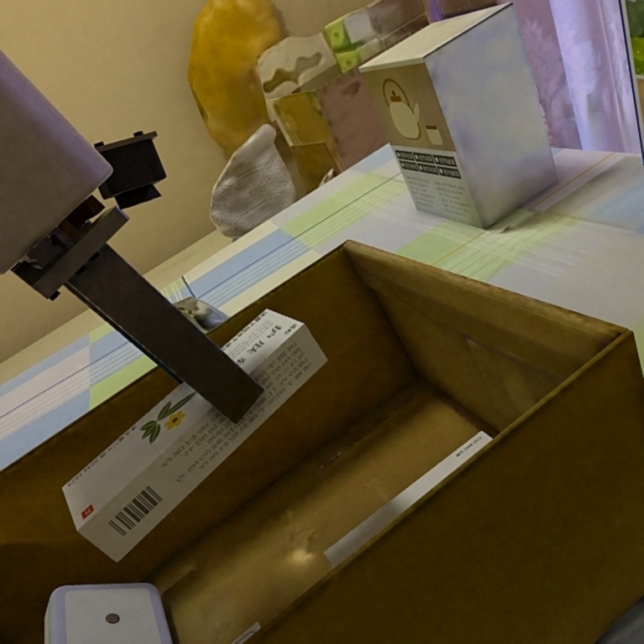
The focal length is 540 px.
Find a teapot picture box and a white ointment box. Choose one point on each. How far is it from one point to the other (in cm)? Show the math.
Teapot picture box: pixel (474, 142), depth: about 52.3 cm
White ointment box: pixel (116, 522), depth: about 21.8 cm
Offset across the image: about 34.5 cm
Depth offset = 52.3 - 21.8 = 30.5 cm
Distance = sqrt(offset across the image^2 + depth offset^2) = sqrt(34.5^2 + 30.5^2) = 46.0 cm
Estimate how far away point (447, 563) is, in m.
0.173
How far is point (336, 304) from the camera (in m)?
0.371
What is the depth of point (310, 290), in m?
0.360
